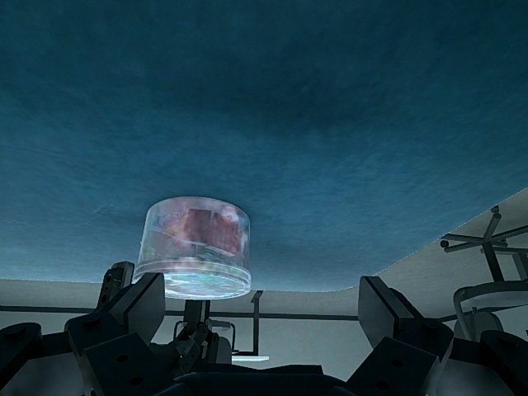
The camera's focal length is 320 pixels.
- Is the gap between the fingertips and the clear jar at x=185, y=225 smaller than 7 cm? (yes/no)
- No.
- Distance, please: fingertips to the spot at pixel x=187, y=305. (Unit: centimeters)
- Distance is 21.1 cm.
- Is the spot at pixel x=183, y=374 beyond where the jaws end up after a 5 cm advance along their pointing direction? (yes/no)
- Yes.
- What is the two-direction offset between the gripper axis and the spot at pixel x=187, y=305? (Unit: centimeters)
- It's 7.8 cm left and 9.8 cm down.
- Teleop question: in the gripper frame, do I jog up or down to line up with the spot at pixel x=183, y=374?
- The gripper should go down.
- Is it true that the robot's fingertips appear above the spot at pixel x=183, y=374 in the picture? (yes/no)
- Yes.
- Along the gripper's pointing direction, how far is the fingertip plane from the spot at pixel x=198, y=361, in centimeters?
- 14.8 cm along the approach axis.
